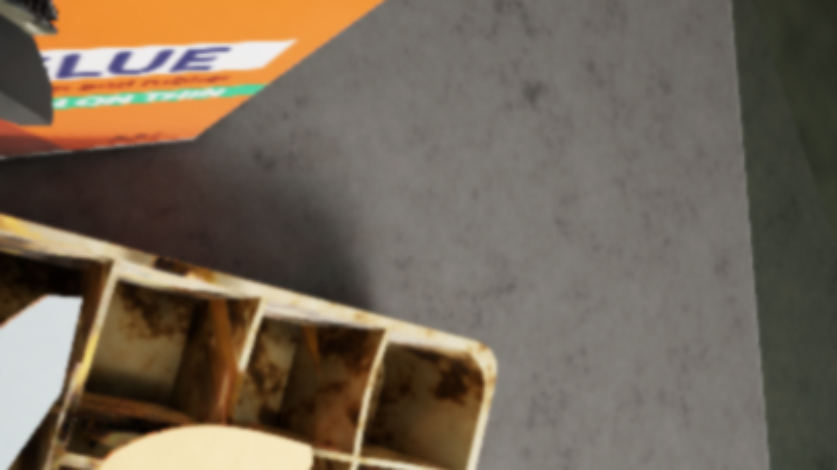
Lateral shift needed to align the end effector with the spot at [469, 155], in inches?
Measured sideways from the fingers, the position of the spot at [469, 155] is 4.6 in right.
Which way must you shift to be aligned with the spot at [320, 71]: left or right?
To reach the spot at [320, 71], the hand has to go right.
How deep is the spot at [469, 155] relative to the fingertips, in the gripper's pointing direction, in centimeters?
Along where the gripper points, the separation between its tips and the spot at [469, 155] is 37.9 cm.
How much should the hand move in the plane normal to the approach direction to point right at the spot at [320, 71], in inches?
To center the spot at [320, 71] on the tool axis, the gripper moves 0.6 in right and 5.9 in up.
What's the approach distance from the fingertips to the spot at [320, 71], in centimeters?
Only counting the approach direction, the spot at [320, 71] is forward of the fingertip plane by 31.3 cm.
